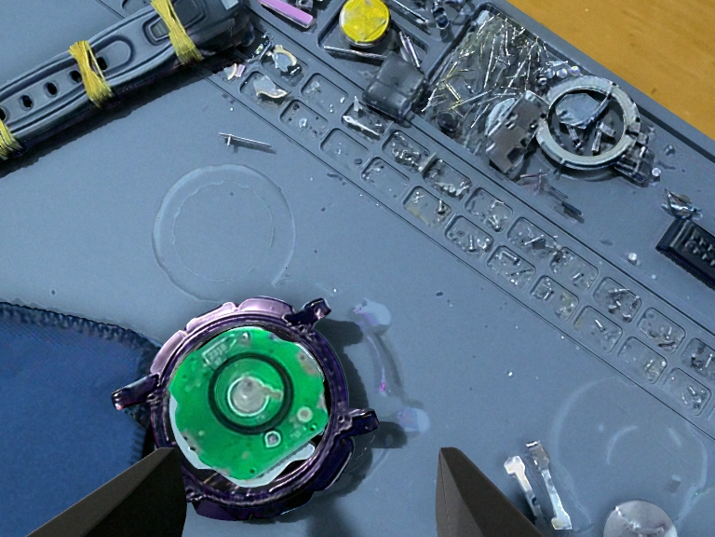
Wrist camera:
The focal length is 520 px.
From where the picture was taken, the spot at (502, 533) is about 0.057 metres away.
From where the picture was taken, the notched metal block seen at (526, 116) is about 0.146 metres away.
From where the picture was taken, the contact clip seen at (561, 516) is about 0.137 metres away.
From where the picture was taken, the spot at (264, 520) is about 0.140 metres away.
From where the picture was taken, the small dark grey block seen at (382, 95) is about 0.145 metres away.
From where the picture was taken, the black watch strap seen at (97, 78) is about 0.142 metres away.
